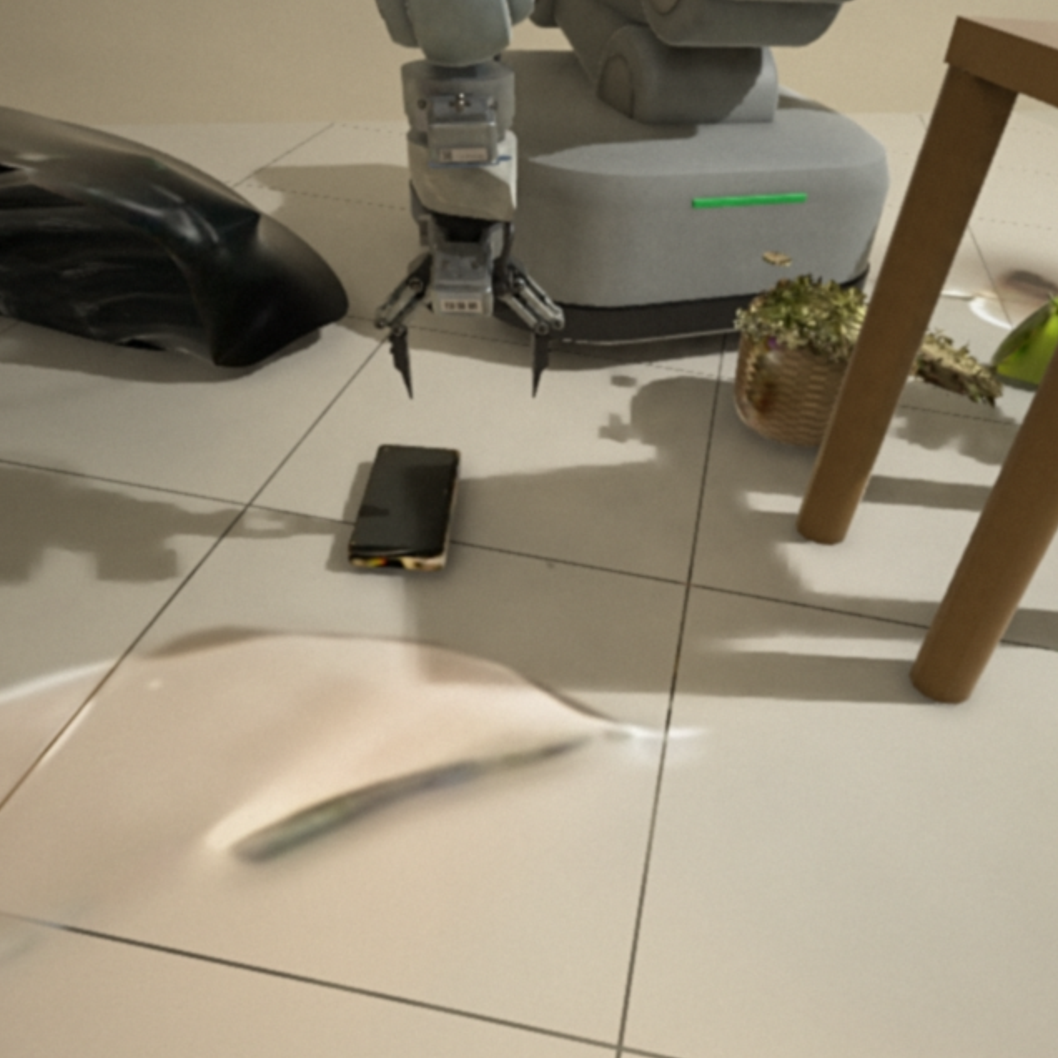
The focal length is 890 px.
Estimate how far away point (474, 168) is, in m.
0.596
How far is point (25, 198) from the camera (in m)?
0.929
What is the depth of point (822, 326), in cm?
93.5
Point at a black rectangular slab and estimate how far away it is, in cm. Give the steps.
Pixel: (391, 528)
Edges: (362, 500), (452, 515)
Size in the image = sqrt((452 - 362)^2 + (515 - 500)^2) = 91 px
Real size ≈ 8.8 cm
Depth = focal length * real size / size in the image = 890 * 8.8 / 91 = 86.1 cm
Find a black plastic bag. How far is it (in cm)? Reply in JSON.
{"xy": [34, 217], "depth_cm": 96.8}
